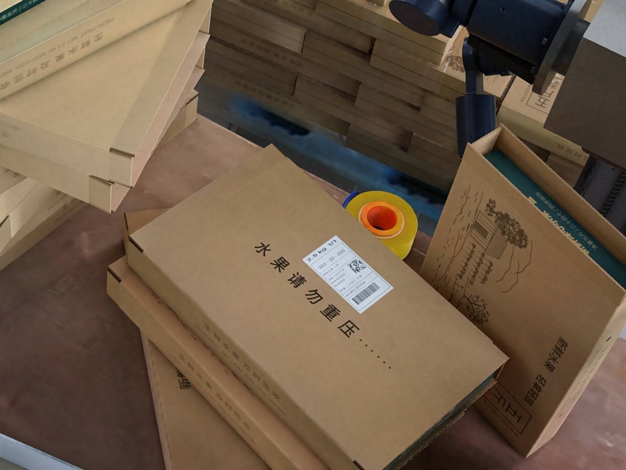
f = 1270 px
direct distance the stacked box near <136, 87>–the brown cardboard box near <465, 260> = 2 feet
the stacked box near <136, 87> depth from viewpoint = 6 feet
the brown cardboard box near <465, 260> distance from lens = 6 feet
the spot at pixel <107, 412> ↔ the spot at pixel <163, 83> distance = 2 feet
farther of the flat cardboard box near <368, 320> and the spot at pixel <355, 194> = The spot at pixel <355, 194>
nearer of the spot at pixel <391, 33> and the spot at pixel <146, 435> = The spot at pixel <146, 435>
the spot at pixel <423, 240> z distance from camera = 8 feet
